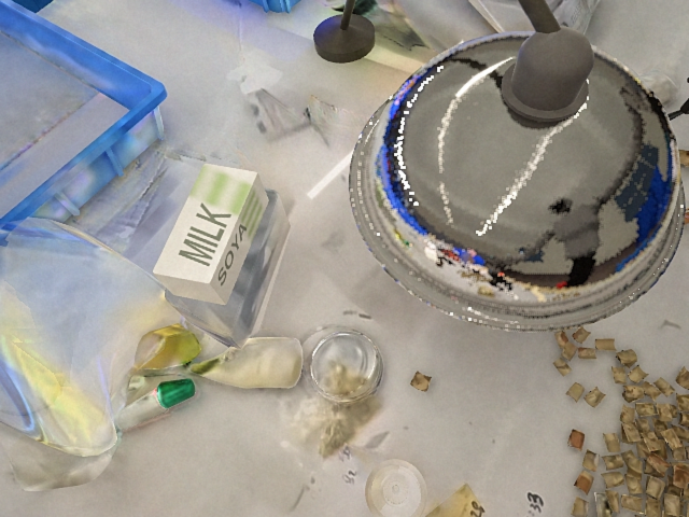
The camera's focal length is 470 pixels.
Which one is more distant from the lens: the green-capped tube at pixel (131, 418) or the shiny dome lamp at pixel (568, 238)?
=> The green-capped tube
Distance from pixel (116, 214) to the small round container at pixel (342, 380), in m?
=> About 0.353 m
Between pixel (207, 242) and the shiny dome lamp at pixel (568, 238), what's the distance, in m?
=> About 0.284 m
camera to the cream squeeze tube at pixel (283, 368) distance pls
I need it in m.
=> About 0.437 m
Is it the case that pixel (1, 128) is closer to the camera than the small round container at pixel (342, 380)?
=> Nope
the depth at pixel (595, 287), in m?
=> About 0.307 m
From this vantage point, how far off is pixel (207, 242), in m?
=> About 0.412 m
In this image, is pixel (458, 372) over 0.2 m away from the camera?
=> Yep
